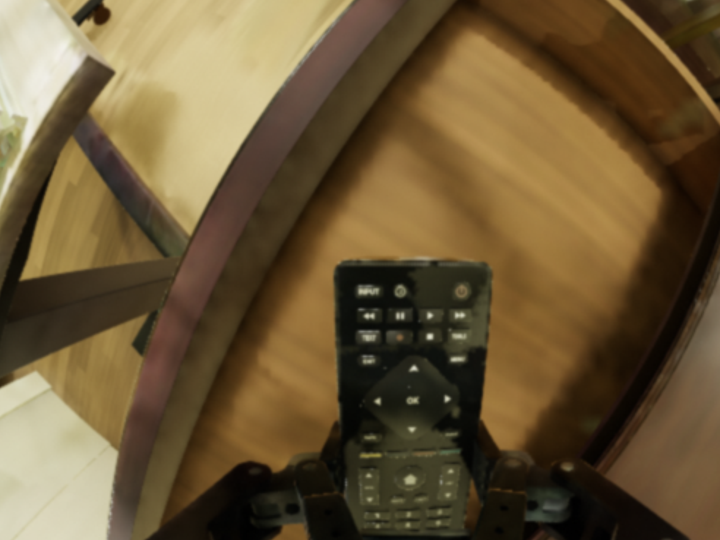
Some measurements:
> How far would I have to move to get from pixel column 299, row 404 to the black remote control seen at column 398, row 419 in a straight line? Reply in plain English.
About 146mm, straight-line.
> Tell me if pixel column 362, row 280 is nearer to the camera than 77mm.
no
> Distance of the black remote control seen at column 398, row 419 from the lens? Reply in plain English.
The depth is 121mm.
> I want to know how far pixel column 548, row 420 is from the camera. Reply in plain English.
245mm.
